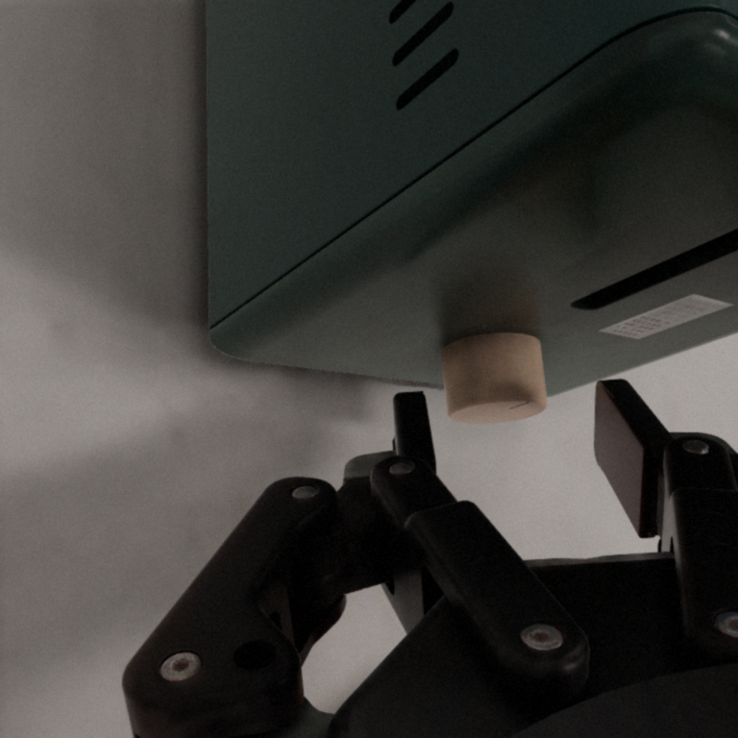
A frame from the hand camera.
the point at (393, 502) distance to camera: 0.150 metres
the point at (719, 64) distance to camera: 0.117 metres
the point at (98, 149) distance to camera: 0.238 metres
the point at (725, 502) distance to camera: 0.135 metres
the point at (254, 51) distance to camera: 0.223 metres
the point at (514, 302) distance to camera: 0.199 metres
